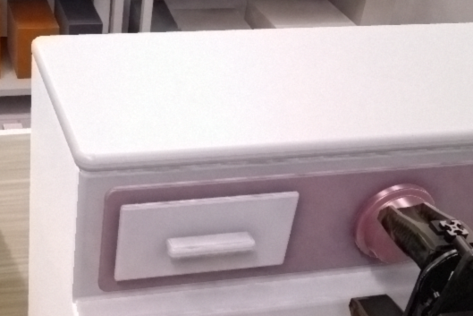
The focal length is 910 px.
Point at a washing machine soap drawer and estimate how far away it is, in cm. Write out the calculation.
Location: (147, 237)
Edge pixels: (117, 243), (291, 229)
Span in pixels = √((291 − 117)² + (243 − 229)²) = 175 px
Physical span ≈ 10.0 cm
Distance = focal length × physical span ÷ span in pixels = 910 × 10.0 ÷ 175 = 52.0 cm
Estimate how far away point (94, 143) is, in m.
0.463
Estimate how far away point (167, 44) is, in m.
0.561
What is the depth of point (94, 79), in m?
0.517
